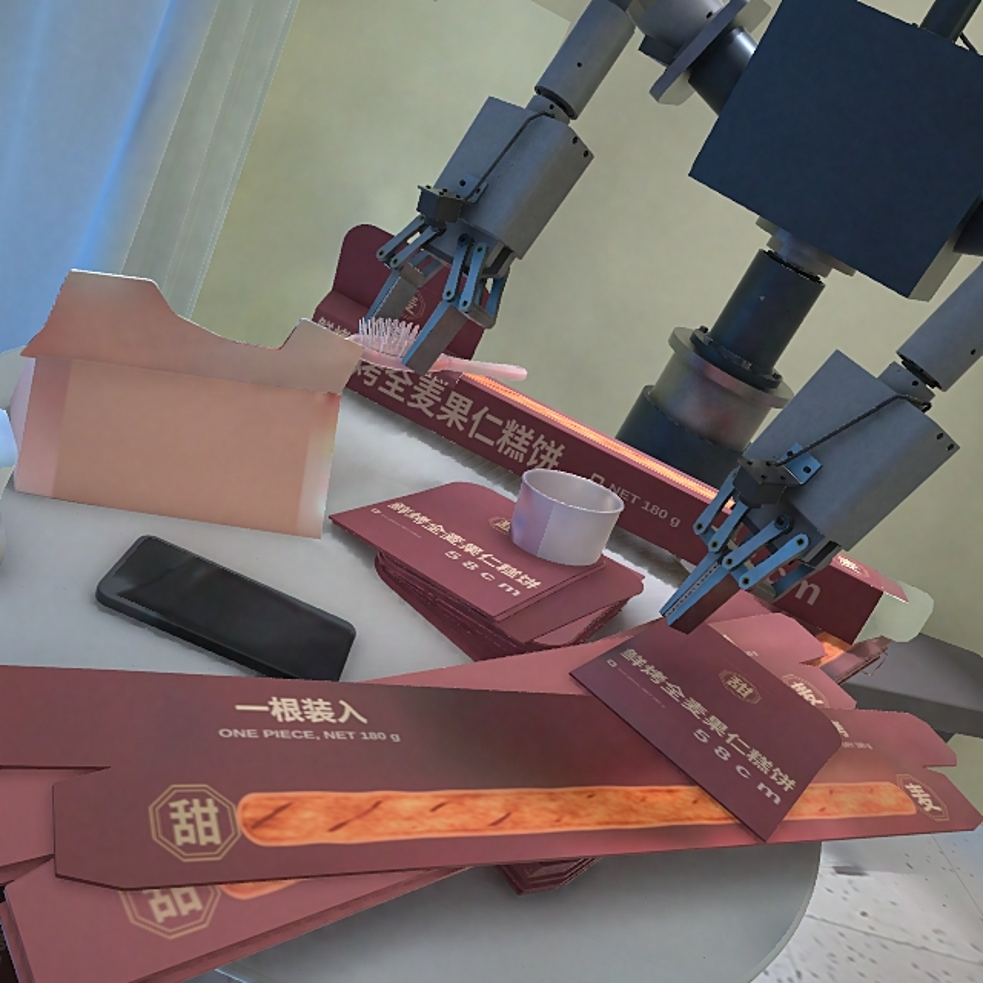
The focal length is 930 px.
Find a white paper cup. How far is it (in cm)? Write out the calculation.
Position in the image: (578, 533)
Endpoints: (514, 505), (611, 530)
Span in pixels = √((611 - 514)² + (530 - 505)²) = 100 px
Physical span ≈ 8.0 cm
Distance = focal length · physical span / span in pixels = 930 · 8.0 / 100 = 74.4 cm
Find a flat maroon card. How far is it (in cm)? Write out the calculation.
Position in the image: (756, 751)
Endpoints: (630, 637), (806, 788)
Span in pixels = √((806 - 630)² + (788 - 637)²) = 232 px
Physical span ≈ 15.4 cm
Distance = focal length · physical span / span in pixels = 930 · 15.4 / 232 = 61.7 cm
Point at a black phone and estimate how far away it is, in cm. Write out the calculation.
Position in the image: (269, 642)
Endpoints: (115, 564), (345, 664)
Span in pixels = √((345 - 115)² + (664 - 564)²) = 251 px
Physical span ≈ 14.6 cm
Distance = focal length · physical span / span in pixels = 930 · 14.6 / 251 = 54.1 cm
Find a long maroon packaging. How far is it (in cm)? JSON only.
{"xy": [306, 782], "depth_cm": 43.3}
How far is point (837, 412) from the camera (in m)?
0.601
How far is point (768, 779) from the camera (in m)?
0.603
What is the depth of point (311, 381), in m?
0.667
